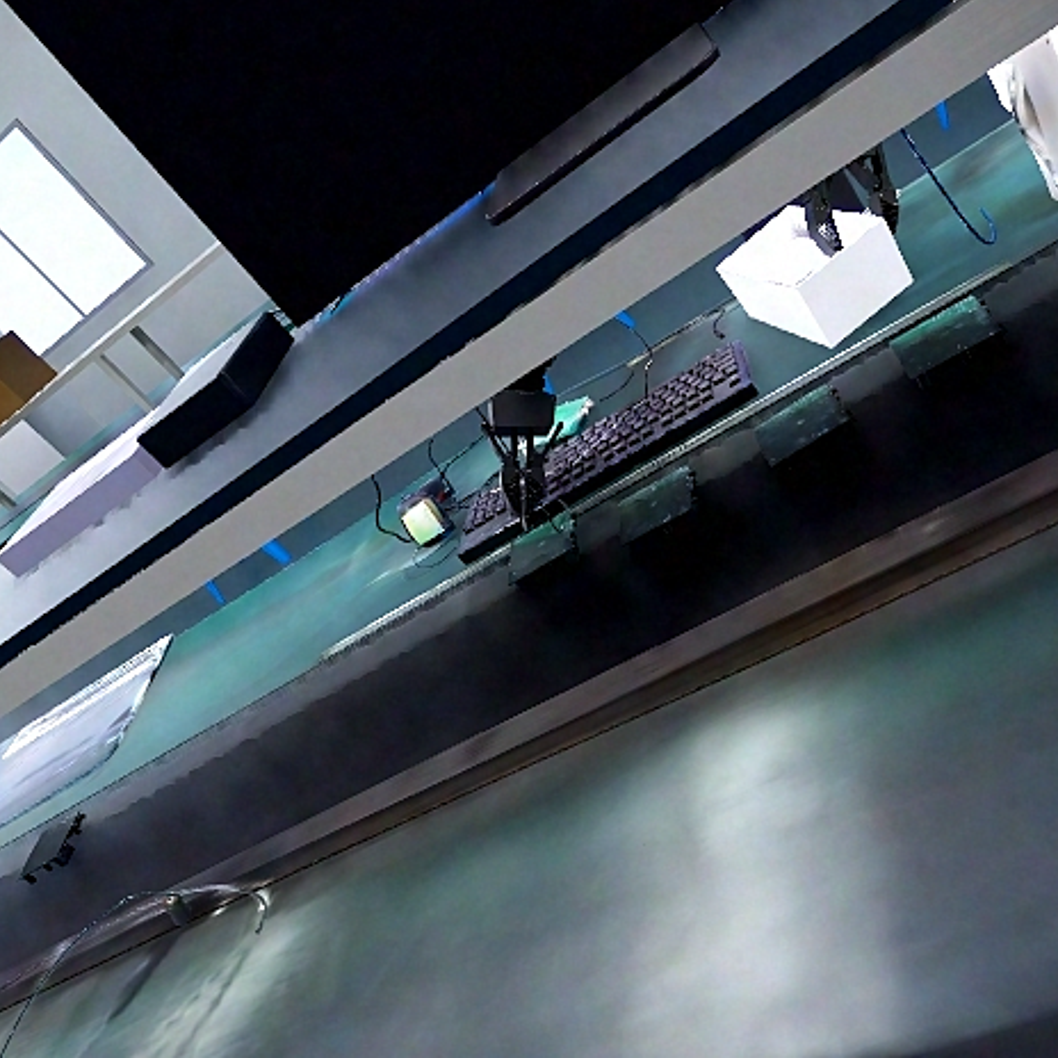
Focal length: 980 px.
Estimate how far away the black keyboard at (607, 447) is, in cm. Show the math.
Physical size ≈ 44.0 cm
Edges: (463, 532), (750, 365)
Size in the image = sqrt((750 - 463)^2 + (532 - 365)^2) = 332 px
Depth = focal length * physical size / size in the image = 980 * 44.0 / 332 = 129.9 cm
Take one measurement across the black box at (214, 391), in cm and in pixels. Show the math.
Physical size ≈ 19.4 cm
Edges: (143, 447), (289, 334)
Size in the image = sqrt((289 - 143)^2 + (447 - 334)^2) = 185 px
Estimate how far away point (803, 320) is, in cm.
115.4
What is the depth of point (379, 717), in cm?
119.0
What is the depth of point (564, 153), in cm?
82.0
